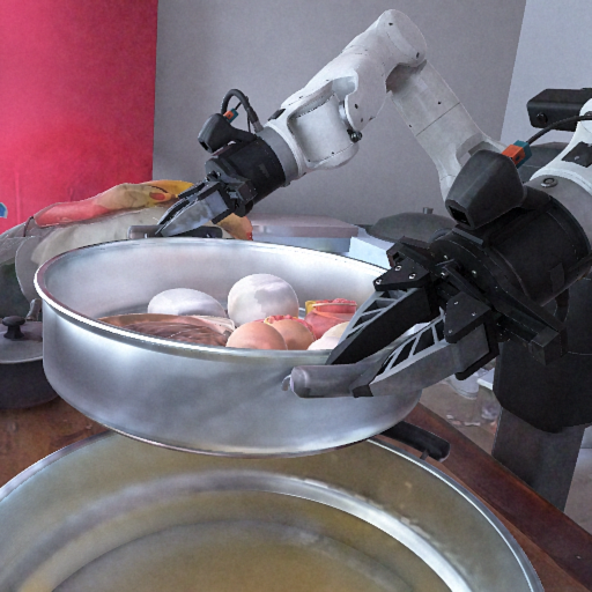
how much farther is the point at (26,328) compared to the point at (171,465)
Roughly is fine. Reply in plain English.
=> Something like 19 inches.
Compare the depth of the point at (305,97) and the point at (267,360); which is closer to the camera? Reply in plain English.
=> I'd say the point at (267,360).
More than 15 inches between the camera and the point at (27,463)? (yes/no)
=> yes
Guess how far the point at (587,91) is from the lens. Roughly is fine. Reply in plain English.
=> Maybe 31 inches.
